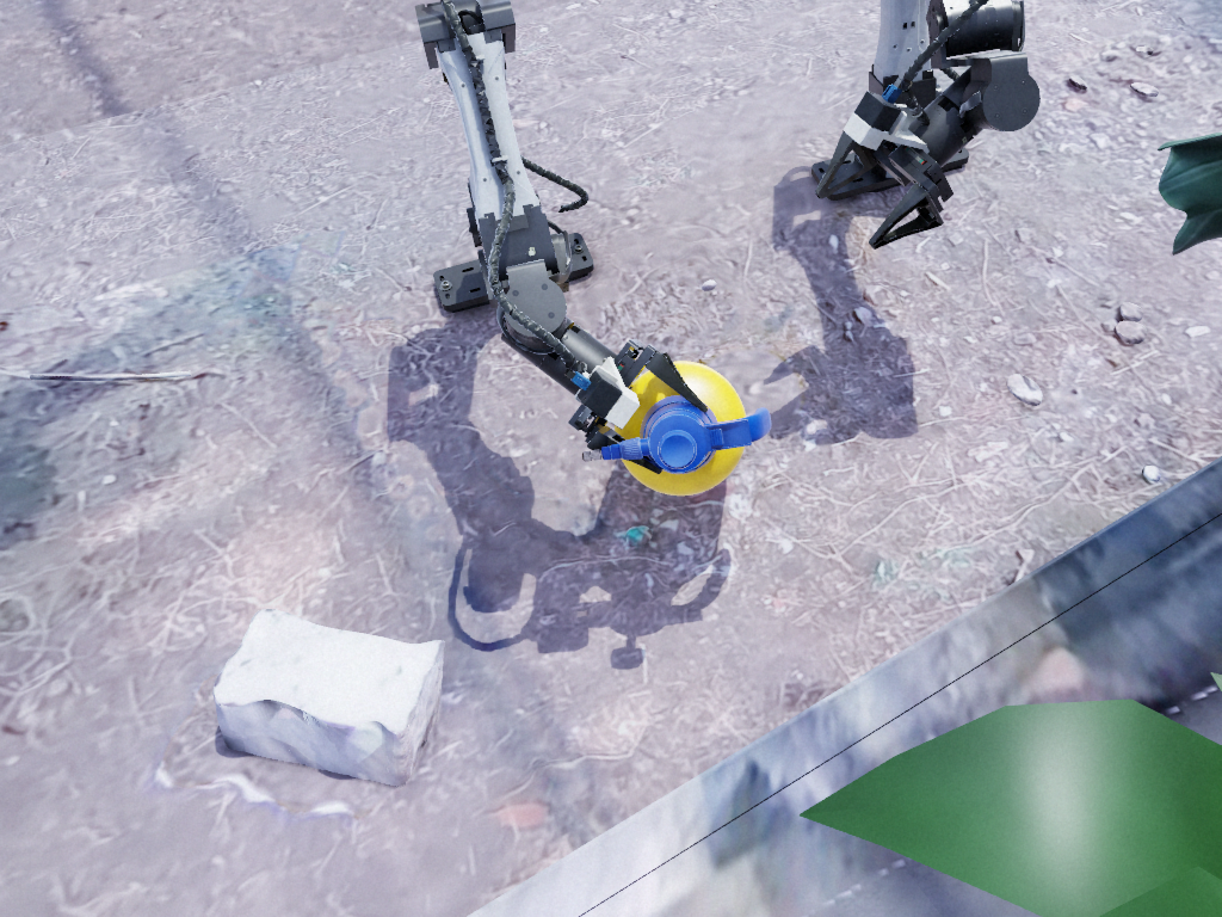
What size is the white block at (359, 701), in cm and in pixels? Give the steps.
Physical size ≈ 22.0 cm
Endpoints: (218, 675), (437, 716)
Size in the image = √((437 − 218)² + (716 − 675)²) = 223 px
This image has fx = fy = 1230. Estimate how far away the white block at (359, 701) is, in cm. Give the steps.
Depth = focal length × physical size ÷ size in the image = 1230 × 22.0 ÷ 223 = 121.3 cm
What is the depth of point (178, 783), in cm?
122.1
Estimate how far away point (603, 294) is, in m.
1.54
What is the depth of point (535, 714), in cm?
123.2
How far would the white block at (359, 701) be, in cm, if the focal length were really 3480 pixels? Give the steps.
Depth = focal length × physical size ÷ size in the image = 3480 × 22.0 ÷ 223 = 343.3 cm
